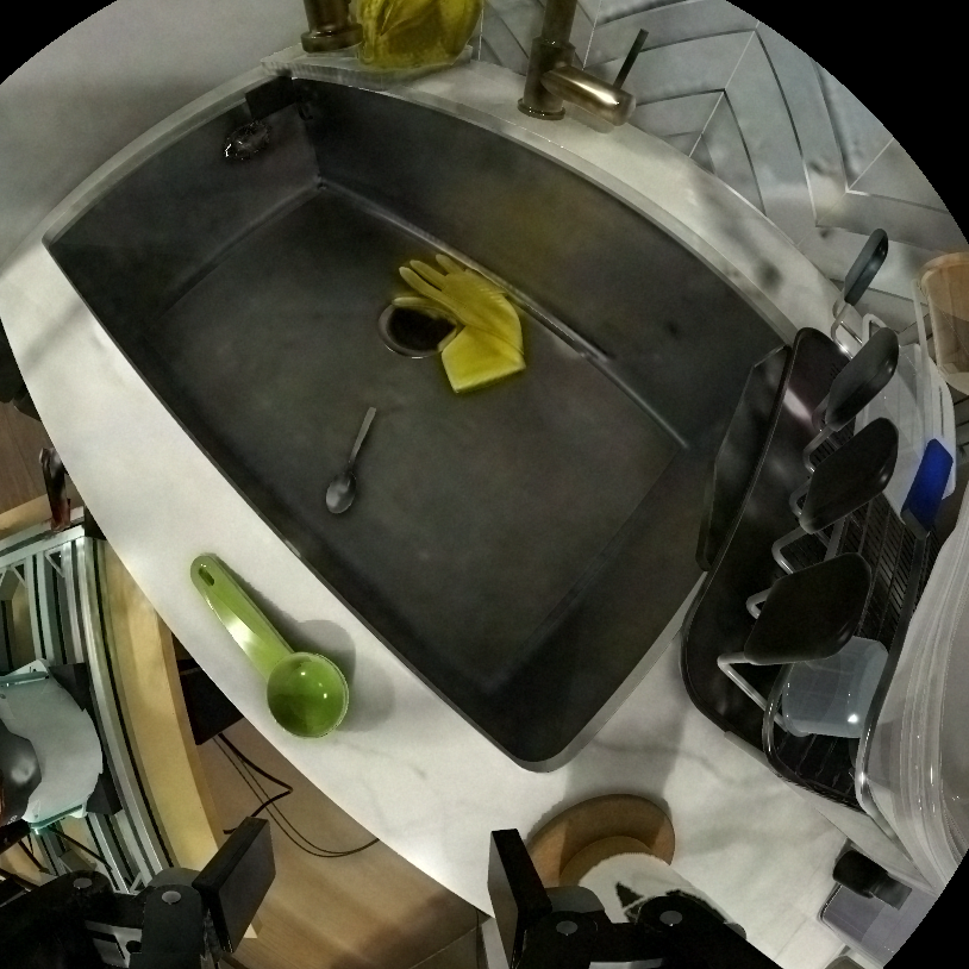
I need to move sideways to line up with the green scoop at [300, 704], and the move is 5.0 cm left.
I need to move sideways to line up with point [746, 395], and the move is 22.9 cm right.
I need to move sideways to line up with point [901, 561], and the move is 42.1 cm right.
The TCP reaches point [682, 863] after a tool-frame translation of 18.0 cm right, 10.6 cm down and 9.9 cm forward.
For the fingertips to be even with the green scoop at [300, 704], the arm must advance 9.9 cm.
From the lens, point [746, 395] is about 21.8 cm away.
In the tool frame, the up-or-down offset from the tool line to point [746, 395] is 20.0 cm up.
